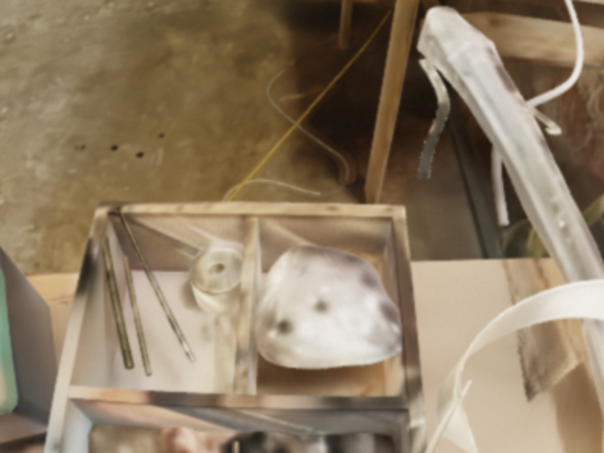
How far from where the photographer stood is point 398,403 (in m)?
0.300

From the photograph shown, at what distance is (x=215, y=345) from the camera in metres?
0.396

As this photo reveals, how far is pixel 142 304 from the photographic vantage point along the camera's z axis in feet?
1.358

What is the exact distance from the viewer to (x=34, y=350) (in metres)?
0.337

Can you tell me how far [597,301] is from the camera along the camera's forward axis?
1.048 feet

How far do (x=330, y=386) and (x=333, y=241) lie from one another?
0.326ft

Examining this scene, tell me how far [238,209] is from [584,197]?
3.498ft

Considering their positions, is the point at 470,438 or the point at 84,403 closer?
the point at 470,438

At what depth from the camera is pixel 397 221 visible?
1.226ft

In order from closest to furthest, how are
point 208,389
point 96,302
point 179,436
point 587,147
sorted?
1. point 179,436
2. point 96,302
3. point 208,389
4. point 587,147

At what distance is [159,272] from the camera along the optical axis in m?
0.431

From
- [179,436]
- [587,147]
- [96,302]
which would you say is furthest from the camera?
[587,147]

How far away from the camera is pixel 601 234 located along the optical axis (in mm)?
1128

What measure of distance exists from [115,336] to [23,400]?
0.354ft

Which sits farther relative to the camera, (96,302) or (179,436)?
(96,302)

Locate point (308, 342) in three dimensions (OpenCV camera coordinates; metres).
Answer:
(0.004, 0.066, 0.324)

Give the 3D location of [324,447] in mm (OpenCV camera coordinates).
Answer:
(13, 132, 327)

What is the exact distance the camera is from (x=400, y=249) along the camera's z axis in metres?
0.360

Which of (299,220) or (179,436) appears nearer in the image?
(179,436)

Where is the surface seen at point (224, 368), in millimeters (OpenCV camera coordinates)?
(-53, 97, 385)

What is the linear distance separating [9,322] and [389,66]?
41.86 inches

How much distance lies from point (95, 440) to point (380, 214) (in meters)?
0.232

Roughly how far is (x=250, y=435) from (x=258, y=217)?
0.458 ft
